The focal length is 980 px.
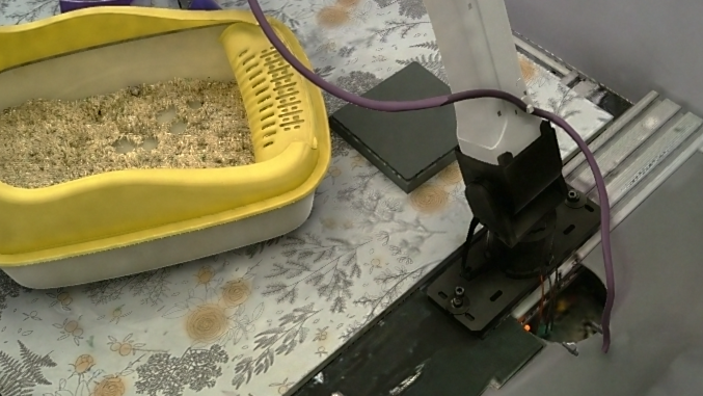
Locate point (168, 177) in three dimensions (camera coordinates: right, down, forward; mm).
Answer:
(-163, -19, 881)

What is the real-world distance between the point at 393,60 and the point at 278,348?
15.68 inches

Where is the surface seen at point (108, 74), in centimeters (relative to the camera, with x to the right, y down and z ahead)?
(-26.8, -13.7, 109.3)

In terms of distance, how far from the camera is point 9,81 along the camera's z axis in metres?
1.063

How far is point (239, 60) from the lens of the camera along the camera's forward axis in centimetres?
103.7

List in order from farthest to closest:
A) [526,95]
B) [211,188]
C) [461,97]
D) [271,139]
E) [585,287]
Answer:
[585,287] → [271,139] → [211,188] → [526,95] → [461,97]

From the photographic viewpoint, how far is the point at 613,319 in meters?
0.931

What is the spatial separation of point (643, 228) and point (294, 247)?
356 millimetres

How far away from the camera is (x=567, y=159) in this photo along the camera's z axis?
1.059 meters

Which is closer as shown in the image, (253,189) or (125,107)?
(253,189)

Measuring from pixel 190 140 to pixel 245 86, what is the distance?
0.315ft

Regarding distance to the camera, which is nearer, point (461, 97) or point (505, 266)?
point (461, 97)

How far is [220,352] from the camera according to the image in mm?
923

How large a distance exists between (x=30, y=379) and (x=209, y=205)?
229 mm

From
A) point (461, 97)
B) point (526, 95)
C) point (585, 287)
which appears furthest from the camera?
point (585, 287)

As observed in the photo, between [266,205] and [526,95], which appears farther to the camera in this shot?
[266,205]

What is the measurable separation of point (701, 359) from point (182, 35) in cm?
63.3

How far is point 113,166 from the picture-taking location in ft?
3.470

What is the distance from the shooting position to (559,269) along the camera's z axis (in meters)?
0.969

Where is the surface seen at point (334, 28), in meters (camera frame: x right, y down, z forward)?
(-0.020, -0.206, 1.193)

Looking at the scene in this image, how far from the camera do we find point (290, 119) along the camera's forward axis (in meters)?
0.970

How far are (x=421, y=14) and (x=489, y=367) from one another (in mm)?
489

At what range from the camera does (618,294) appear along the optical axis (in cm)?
94.8
